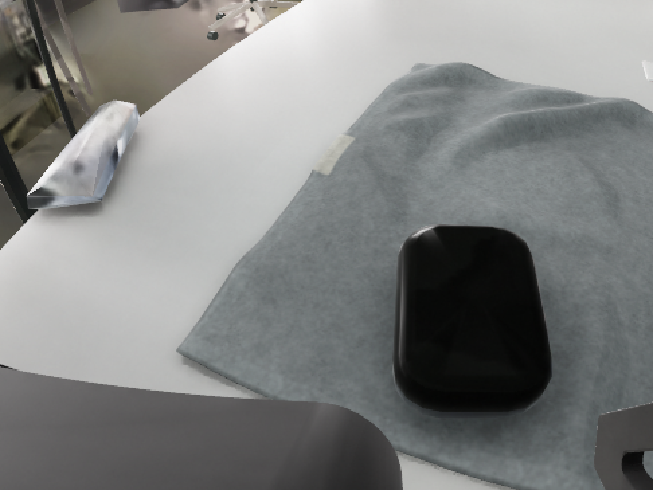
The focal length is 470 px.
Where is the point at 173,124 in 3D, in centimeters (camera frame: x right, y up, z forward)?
(-13.4, 10.4, 38.6)

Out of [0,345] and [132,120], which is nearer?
[0,345]

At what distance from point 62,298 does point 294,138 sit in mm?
199

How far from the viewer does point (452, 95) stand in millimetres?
361

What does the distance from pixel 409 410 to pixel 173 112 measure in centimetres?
33.5

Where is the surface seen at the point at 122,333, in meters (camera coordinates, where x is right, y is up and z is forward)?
(-0.112, -0.047, 0.238)

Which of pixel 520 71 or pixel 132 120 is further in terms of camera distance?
pixel 520 71

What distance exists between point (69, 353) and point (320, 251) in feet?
0.504

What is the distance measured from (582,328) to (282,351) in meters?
0.144

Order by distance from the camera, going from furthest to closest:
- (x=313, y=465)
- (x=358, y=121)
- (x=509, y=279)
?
(x=358, y=121)
(x=509, y=279)
(x=313, y=465)

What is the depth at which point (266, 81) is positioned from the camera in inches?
16.67

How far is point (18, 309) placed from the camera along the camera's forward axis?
0.257 meters

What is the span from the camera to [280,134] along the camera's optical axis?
35.3 cm

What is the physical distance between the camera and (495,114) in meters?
0.334

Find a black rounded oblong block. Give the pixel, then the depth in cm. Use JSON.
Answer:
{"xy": [477, 367], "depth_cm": 16.4}

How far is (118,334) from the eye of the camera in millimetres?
237

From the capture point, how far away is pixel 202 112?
1.296 ft

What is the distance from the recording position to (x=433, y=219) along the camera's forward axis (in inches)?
10.54
